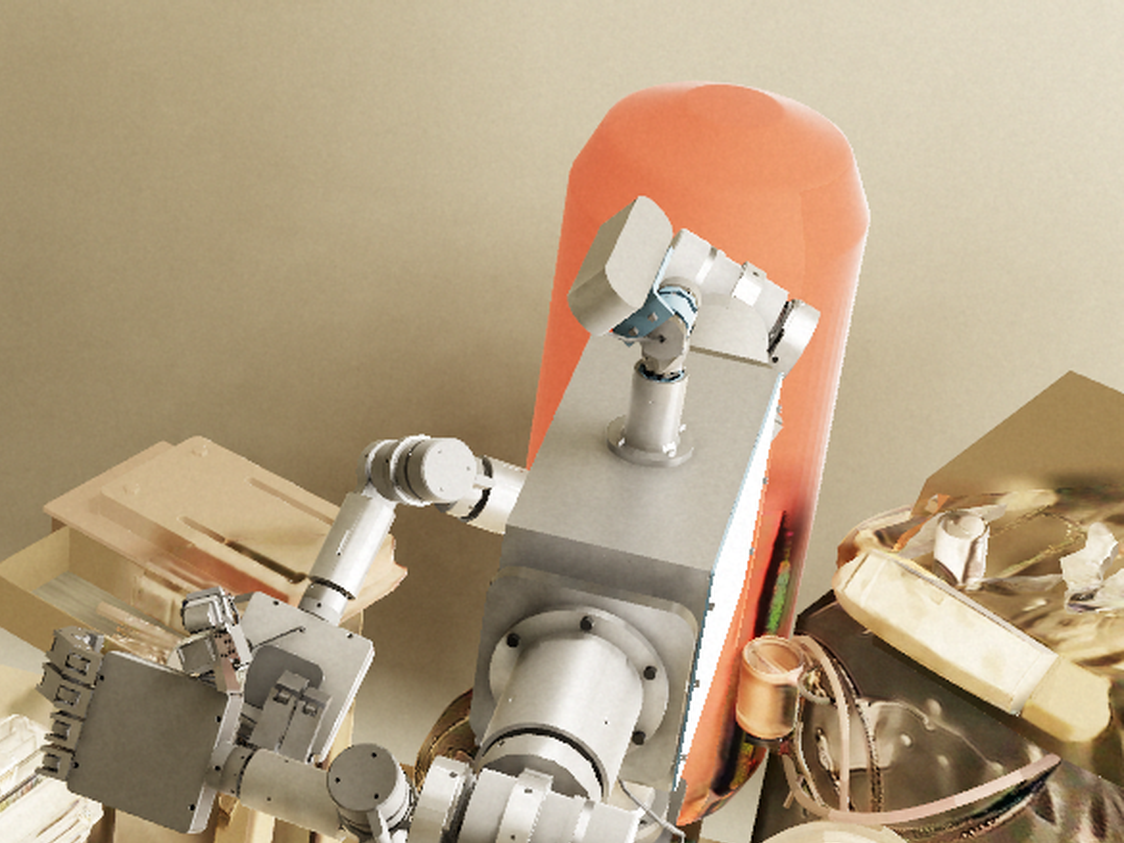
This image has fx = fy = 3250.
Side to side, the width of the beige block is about 10 centimeters.
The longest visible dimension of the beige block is 27 centimeters.
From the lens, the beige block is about 386 centimeters away.
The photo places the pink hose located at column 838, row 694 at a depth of 404 centimeters.
